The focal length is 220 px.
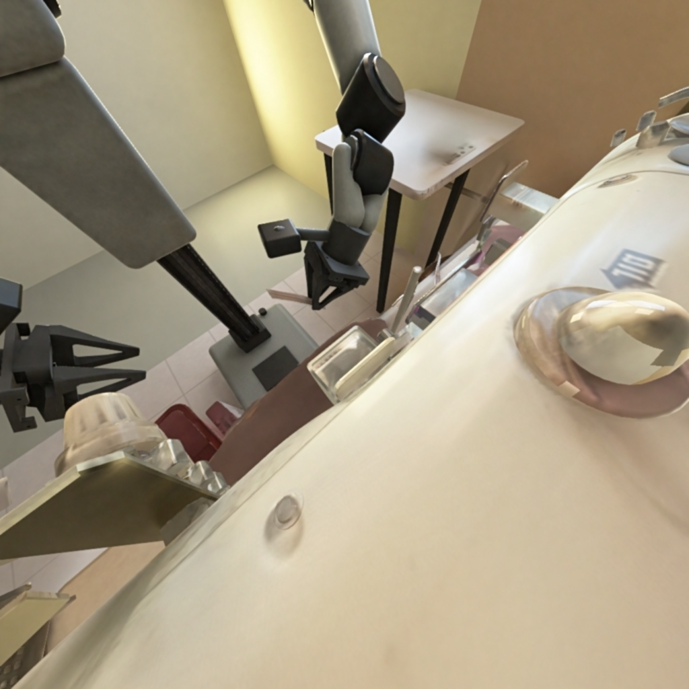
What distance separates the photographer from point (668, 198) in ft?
0.269

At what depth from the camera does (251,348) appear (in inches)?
44.30

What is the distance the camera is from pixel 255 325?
3.458 feet

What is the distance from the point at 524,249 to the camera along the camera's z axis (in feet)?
0.301

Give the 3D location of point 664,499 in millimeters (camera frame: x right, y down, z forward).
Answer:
(61, 29, 42)

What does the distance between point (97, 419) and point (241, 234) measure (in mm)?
2157

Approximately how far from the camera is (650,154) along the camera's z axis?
10.1 centimetres

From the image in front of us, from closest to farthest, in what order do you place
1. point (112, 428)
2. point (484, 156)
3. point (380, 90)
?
point (112, 428), point (380, 90), point (484, 156)

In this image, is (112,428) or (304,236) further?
(304,236)

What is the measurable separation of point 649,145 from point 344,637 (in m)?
0.219

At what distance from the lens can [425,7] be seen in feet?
2.643

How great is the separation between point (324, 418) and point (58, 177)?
598 millimetres

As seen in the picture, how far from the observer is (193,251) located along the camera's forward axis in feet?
2.187

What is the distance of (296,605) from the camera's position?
40mm

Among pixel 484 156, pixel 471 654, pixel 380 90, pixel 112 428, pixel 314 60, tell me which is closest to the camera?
pixel 471 654

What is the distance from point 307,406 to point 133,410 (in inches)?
11.89

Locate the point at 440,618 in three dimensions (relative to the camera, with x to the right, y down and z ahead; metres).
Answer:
(0.016, 0.046, 0.037)

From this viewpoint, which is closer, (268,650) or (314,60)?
(268,650)

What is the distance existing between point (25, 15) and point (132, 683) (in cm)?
57.5

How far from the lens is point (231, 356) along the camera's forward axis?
3.731 feet

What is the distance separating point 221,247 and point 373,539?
2.182 meters

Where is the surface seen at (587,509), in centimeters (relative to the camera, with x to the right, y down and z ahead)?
(4.6, 3.1, 4.2)

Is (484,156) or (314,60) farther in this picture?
(314,60)
